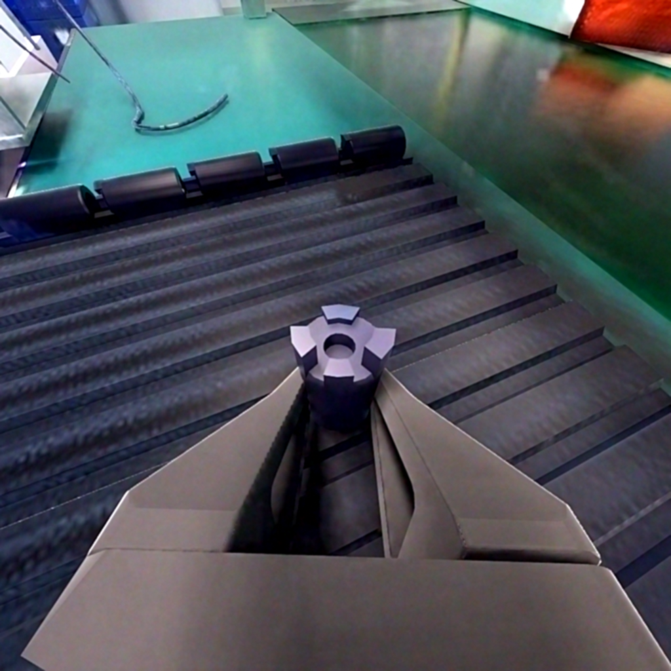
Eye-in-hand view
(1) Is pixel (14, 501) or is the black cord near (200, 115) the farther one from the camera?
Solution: the black cord near (200, 115)
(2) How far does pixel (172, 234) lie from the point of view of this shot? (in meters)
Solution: 0.197 meters
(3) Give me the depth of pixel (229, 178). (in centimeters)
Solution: 21.2 centimeters
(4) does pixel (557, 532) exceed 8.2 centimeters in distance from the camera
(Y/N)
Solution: N
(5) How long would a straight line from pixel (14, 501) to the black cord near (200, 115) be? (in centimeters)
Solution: 37.7 centimeters
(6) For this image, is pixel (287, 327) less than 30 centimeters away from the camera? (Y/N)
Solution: Y
